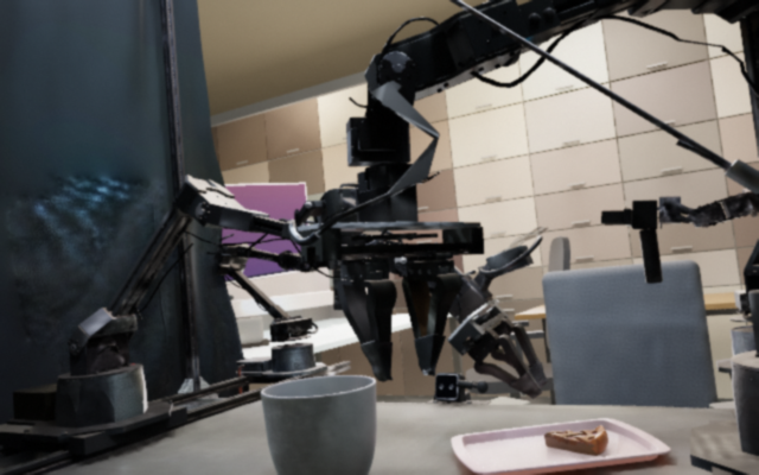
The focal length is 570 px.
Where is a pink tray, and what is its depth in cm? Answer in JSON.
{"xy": [511, 451], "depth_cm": 67.6}
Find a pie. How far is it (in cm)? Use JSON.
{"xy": [586, 447], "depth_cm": 63.6}
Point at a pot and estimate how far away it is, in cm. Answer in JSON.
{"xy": [338, 422], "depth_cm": 56.1}
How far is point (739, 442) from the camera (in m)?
0.513
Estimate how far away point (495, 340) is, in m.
0.665
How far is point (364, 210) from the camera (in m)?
0.461
